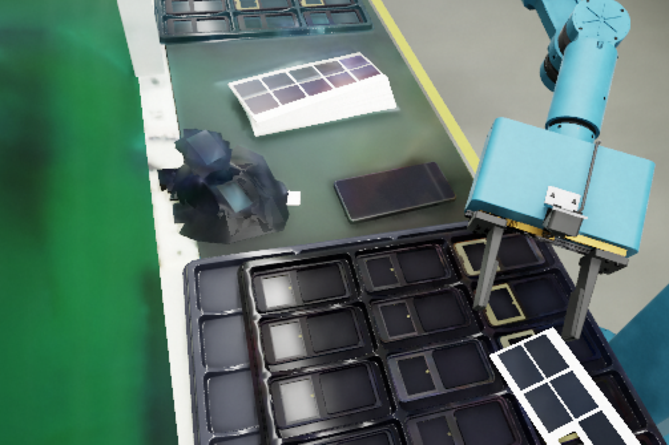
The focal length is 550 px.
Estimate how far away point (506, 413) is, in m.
0.539
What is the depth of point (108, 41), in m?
0.914
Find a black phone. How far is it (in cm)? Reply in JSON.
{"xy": [398, 193], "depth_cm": 74.1}
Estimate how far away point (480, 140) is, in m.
2.147
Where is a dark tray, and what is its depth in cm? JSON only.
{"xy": [264, 373], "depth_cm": 53.6}
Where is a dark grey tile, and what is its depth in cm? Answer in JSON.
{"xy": [516, 367], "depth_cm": 55.9}
